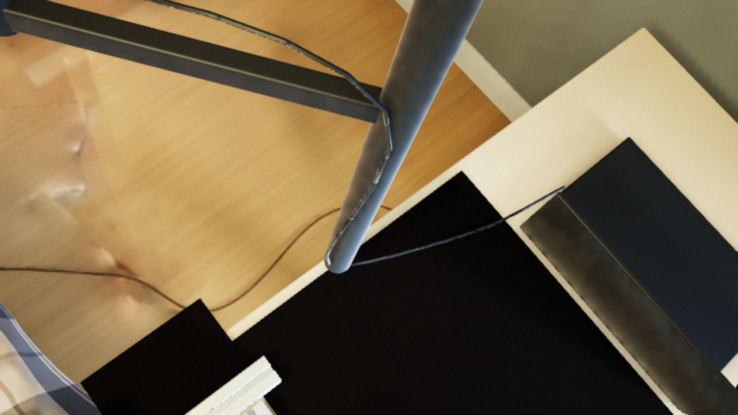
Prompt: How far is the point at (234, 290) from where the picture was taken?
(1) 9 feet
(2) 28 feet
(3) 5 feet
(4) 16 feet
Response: 3

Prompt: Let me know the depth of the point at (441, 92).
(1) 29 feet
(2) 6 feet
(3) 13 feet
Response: 2

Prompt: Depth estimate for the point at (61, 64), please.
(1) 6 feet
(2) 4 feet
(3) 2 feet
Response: 1

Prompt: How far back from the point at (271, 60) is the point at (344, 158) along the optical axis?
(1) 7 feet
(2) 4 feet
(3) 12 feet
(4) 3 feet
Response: 2

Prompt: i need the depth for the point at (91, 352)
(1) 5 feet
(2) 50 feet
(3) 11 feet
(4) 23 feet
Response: 1

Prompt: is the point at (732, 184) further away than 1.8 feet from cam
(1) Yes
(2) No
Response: 1

